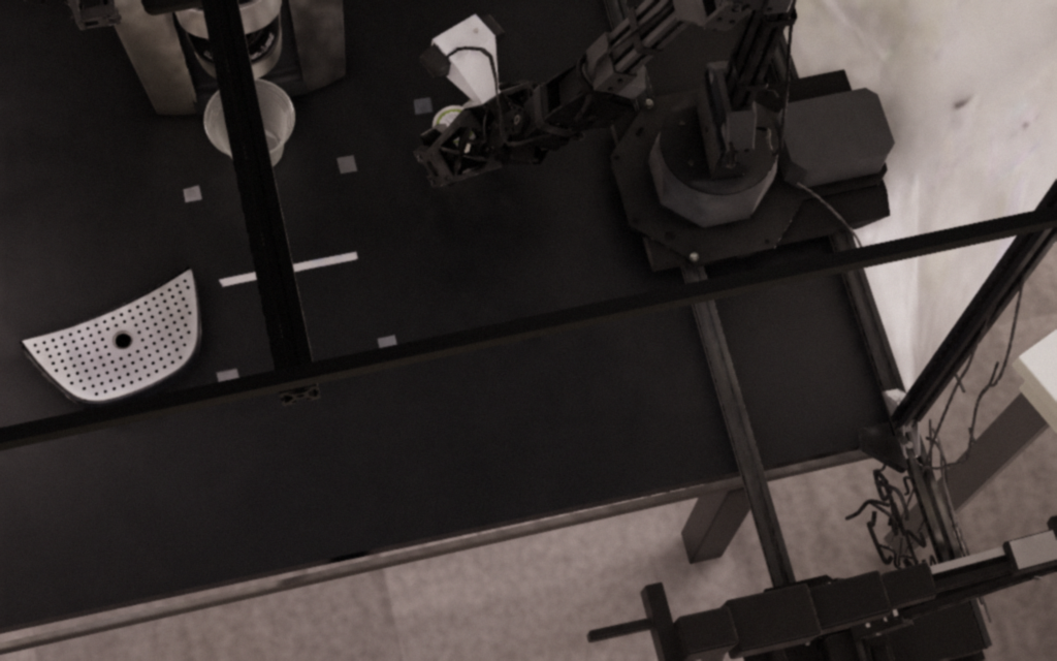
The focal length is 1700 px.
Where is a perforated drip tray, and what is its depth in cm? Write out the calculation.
Pixel: (75, 359)
Endpoints: (52, 377), (198, 315)
Size in the image = √((198 - 52)² + (377 - 315)²) = 159 px
Real size ≈ 15.9 cm
Distance from the camera = focal length · real size / size in the image = 1700 · 15.9 / 159 = 170.0 cm
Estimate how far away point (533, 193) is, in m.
1.855
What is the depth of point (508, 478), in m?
1.738
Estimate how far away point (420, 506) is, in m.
1.723
